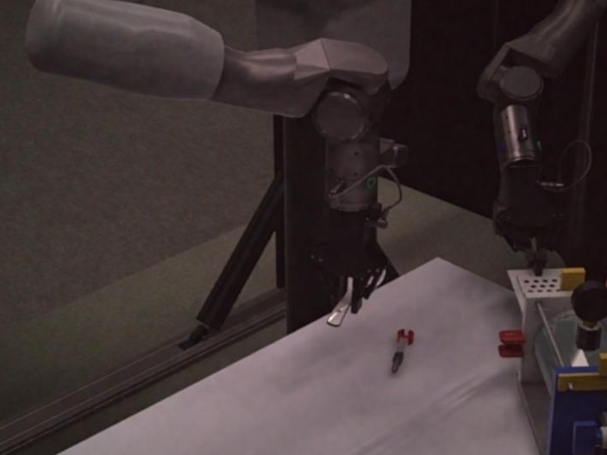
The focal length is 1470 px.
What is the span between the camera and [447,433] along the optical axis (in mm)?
1693

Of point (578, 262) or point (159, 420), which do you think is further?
point (578, 262)

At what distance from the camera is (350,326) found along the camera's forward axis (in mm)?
1900

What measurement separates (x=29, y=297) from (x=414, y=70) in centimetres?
106.9

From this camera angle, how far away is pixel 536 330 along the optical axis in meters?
1.719

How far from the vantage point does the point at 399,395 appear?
1760 millimetres

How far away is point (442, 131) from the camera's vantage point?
138.59 inches

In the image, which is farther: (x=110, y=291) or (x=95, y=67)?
(x=110, y=291)

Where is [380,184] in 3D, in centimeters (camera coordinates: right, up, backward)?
(19.2, 10.6, -366.5)

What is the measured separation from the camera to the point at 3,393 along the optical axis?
9.245 feet

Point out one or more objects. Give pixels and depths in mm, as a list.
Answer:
- white soup spoon (333, 320): 1712 mm
- gauge (585, 303): 1610 mm
- stopcock plug (591, 439): 1543 mm

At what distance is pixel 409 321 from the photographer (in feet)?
6.265

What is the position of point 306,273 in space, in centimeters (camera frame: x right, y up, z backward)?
(0.4, -6.4, -204.7)

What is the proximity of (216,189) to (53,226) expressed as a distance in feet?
1.402

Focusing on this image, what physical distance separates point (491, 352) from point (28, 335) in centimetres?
140.8

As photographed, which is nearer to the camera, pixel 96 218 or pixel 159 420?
pixel 159 420

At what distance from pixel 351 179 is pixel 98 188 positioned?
2.076 metres

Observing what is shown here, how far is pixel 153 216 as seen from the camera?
349.7 centimetres
